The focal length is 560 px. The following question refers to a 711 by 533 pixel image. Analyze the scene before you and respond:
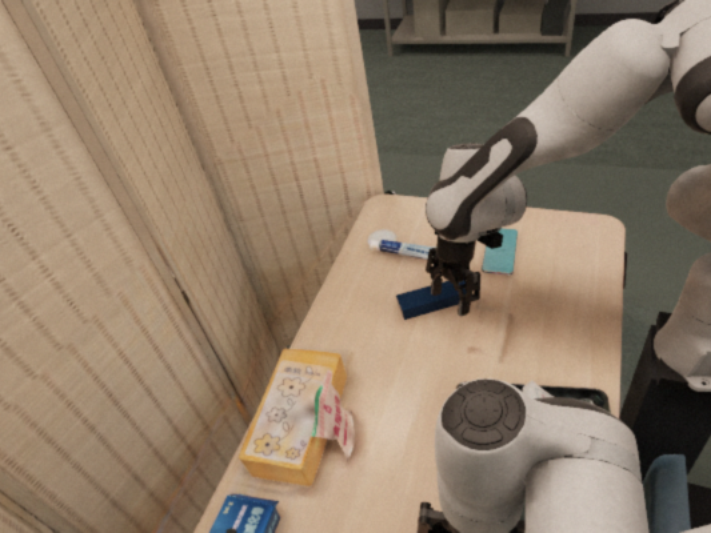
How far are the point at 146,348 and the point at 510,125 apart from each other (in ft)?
2.767

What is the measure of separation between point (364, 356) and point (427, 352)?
0.449 ft

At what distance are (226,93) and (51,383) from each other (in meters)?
0.819

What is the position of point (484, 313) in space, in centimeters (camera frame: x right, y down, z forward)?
(29.3, 10.7, 127.0)

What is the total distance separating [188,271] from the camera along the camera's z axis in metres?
1.287

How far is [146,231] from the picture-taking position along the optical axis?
1.090 m

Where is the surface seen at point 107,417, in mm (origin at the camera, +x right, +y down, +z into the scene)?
(-502, 306, 1130)

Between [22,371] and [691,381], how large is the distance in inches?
47.04

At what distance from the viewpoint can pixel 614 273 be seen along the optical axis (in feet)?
4.269

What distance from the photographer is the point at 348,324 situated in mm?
1305

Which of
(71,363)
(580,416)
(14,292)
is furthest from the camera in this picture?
(71,363)

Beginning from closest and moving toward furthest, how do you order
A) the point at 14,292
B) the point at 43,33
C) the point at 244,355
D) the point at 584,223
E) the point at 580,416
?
the point at 580,416 → the point at 43,33 → the point at 14,292 → the point at 584,223 → the point at 244,355

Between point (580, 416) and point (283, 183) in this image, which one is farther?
point (283, 183)

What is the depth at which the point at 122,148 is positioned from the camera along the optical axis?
1.049 meters

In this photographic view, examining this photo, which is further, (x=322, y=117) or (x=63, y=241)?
(x=322, y=117)

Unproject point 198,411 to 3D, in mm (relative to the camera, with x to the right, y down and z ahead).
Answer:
(-385, 354, 1368)

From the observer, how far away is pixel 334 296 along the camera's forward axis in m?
1.375

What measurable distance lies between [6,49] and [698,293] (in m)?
1.154

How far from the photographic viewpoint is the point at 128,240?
106.4 centimetres

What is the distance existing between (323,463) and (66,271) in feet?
1.908

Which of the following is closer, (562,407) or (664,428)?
(562,407)

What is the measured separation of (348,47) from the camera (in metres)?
1.377

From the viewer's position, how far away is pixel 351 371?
1209 millimetres
